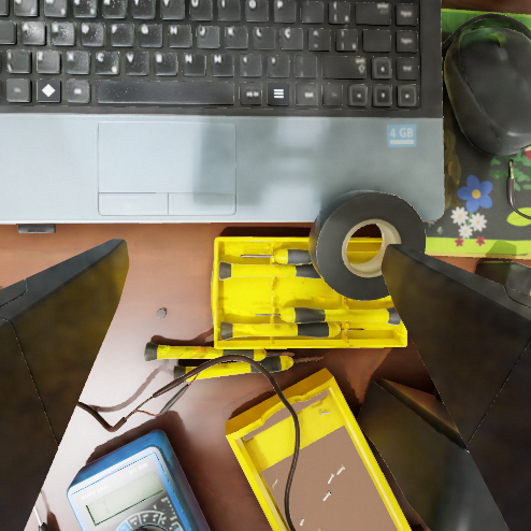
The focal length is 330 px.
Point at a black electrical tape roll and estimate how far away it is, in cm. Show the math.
Location: (387, 211)
Edge pixels: (327, 285), (400, 197)
Size in pixels = √((400 - 327)² + (285 - 197)²) = 114 px
Real size ≈ 7.1 cm
Distance = focal length · real size / size in pixels = 330 · 7.1 / 114 = 20.6 cm
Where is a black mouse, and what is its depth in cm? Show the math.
Location: (516, 96)
Edge pixels: (478, 26), (527, 148)
Size in pixels = √((527 - 478)² + (148 - 26)²) = 131 px
Real size ≈ 9.8 cm
Distance = focal length · real size / size in pixels = 330 · 9.8 / 131 = 24.7 cm
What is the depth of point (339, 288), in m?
0.216
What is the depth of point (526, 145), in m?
0.244
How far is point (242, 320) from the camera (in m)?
0.241
